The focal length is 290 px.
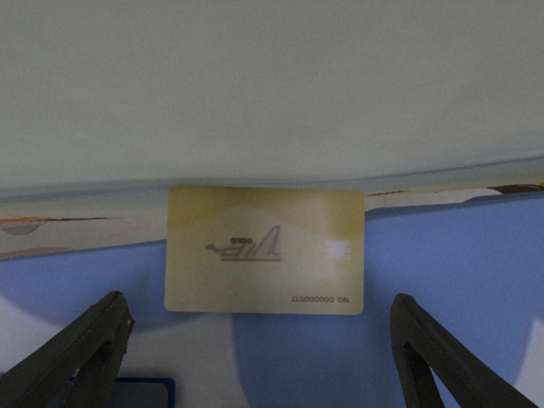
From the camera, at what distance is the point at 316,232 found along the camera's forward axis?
125 mm

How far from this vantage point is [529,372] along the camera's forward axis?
0.13 metres

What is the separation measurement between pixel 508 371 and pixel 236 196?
143 mm

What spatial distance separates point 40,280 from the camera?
0.13 meters

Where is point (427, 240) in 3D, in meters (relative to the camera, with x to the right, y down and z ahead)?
(0.070, 0.017, 0.127)

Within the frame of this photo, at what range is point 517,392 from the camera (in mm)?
60

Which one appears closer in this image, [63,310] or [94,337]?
[94,337]

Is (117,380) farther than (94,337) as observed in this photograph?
Yes

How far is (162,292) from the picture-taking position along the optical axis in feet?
0.41

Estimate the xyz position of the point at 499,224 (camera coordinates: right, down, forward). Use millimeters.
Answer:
(102, 10, 128)

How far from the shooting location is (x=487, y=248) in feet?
0.42

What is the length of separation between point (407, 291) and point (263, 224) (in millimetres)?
70

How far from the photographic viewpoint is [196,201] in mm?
125

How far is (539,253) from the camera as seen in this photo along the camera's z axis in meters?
0.13

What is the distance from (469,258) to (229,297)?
108mm

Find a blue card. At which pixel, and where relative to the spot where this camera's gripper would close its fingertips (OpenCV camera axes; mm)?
(170, 388), offset (-39, 44, 23)

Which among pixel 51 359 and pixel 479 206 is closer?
pixel 51 359
